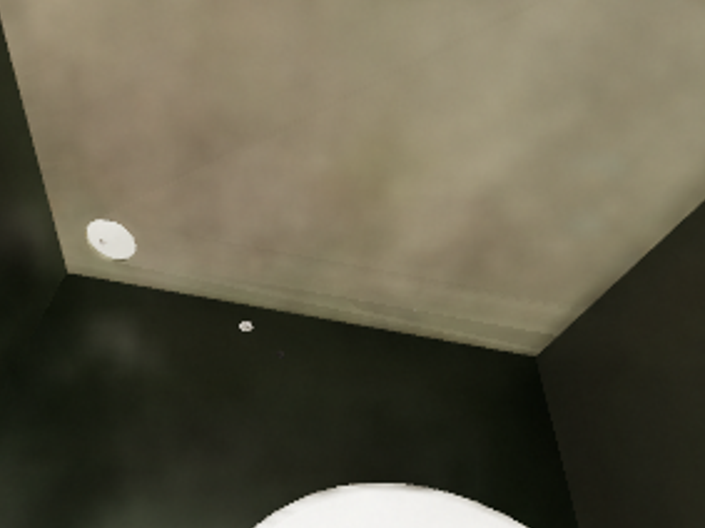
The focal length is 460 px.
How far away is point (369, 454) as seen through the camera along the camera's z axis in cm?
22.9

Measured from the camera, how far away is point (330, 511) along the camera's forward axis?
12.7cm

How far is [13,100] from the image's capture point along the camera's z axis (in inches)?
7.26

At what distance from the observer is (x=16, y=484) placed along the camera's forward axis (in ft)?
0.506

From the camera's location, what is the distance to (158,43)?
0.187m

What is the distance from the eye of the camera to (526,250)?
26.2 cm

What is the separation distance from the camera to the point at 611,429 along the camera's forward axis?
9.53 inches

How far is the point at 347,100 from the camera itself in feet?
0.688

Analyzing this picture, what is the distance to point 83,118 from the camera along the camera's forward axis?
200 mm
